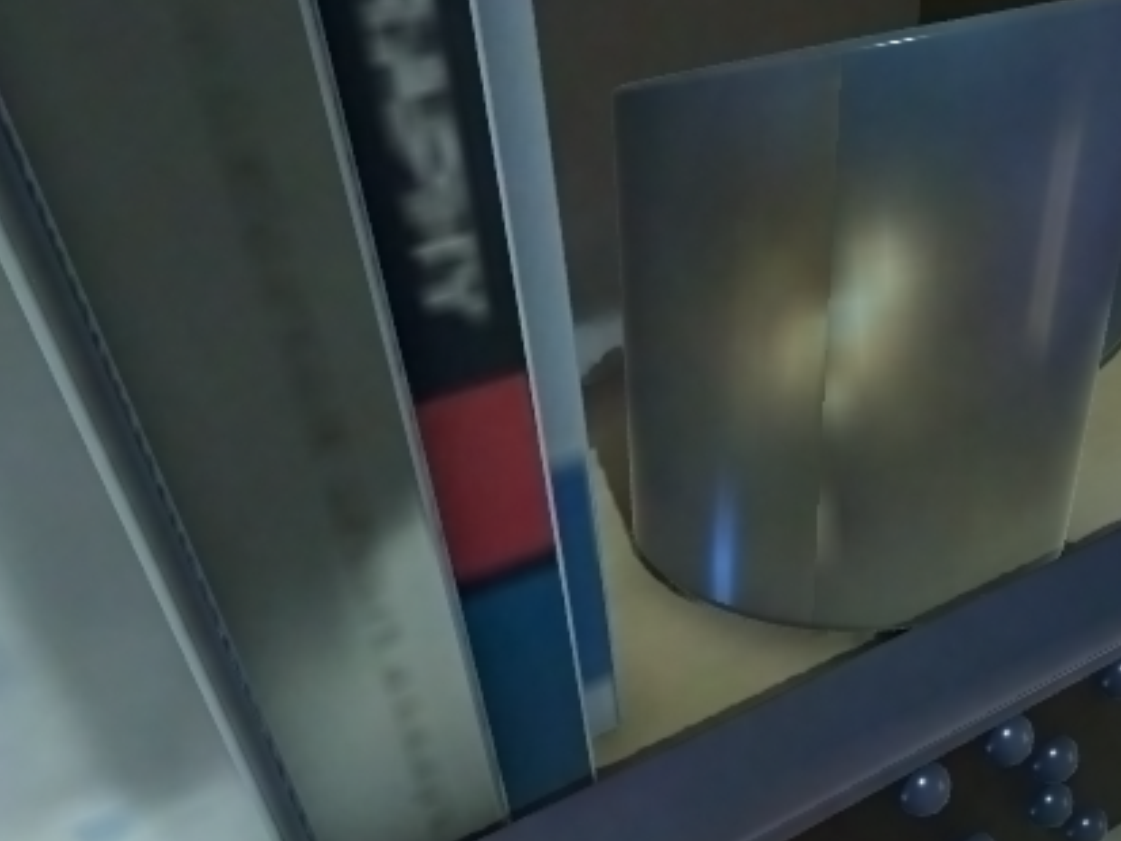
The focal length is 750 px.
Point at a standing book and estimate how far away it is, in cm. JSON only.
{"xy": [158, 231], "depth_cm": 5.6}
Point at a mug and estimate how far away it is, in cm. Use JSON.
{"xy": [954, 305], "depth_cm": 11.2}
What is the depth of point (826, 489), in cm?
12.7
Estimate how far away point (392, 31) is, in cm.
6.3
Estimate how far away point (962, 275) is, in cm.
11.0
